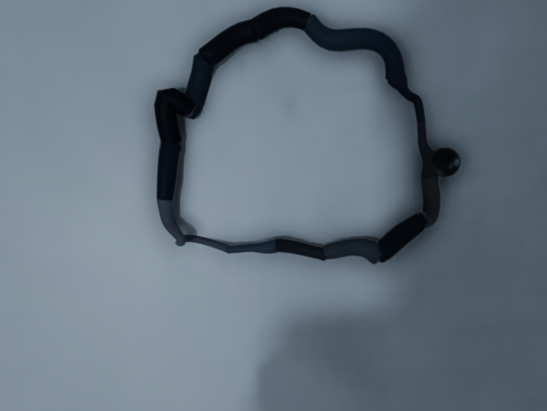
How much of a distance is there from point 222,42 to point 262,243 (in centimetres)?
5.4

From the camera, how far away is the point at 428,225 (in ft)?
0.435

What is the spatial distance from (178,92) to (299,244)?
0.172ft

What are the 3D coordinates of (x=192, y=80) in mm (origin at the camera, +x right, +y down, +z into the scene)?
(-22, -34, 130)

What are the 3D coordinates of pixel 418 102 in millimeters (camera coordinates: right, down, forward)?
(39, -27, 130)

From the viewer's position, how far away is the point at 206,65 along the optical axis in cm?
12.7

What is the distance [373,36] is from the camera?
126 mm

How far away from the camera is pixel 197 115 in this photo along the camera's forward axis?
13.1 centimetres

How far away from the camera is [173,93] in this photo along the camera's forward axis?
12.6 centimetres

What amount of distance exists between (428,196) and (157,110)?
0.077 m

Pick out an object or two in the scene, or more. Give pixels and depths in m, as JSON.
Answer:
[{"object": "black cord bracelet", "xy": [171, 97], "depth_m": 0.126}]

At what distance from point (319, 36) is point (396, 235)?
0.057 meters

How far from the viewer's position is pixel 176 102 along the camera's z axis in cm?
12.6

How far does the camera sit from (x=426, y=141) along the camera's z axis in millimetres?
131

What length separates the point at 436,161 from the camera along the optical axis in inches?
5.13
